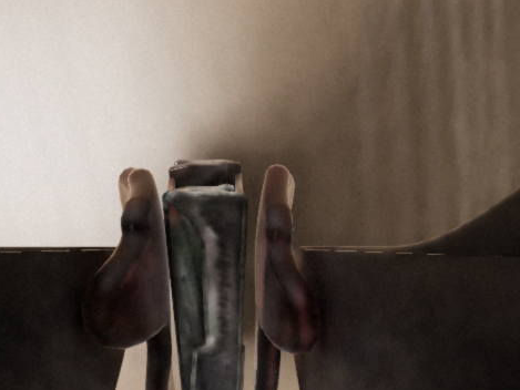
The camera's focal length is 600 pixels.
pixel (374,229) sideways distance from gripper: 1.4 in to the right
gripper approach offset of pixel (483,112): 1.2 in
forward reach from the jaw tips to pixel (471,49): 1.4 in
